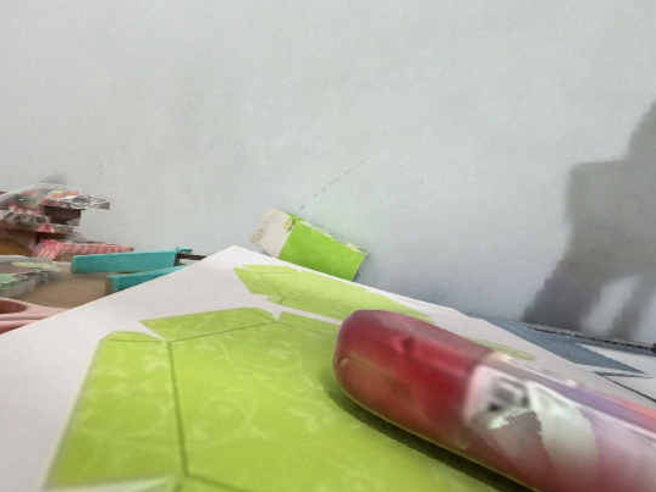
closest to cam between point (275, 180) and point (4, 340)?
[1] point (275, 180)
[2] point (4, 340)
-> [2]
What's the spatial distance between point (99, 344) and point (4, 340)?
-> 23 millimeters
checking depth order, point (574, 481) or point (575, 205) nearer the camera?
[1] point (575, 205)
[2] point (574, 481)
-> [2]
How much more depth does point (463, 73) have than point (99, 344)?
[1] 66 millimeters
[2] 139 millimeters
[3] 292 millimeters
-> [3]
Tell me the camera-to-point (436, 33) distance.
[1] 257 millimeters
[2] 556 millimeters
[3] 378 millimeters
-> [3]
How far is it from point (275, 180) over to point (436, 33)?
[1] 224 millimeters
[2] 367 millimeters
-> [1]
